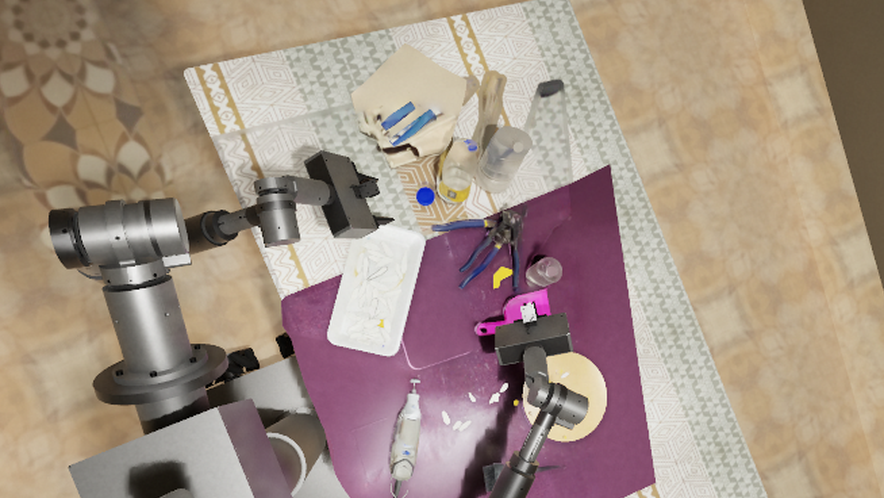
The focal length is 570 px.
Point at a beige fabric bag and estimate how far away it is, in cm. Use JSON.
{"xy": [398, 95], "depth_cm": 132.0}
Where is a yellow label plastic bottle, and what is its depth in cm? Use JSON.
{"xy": [454, 164], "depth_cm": 126.8}
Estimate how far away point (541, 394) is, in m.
0.981
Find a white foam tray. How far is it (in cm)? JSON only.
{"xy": [412, 246], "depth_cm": 131.1}
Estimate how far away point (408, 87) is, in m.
1.314
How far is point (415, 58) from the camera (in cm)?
131.5
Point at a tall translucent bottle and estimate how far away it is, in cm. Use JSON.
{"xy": [496, 164], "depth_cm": 130.0}
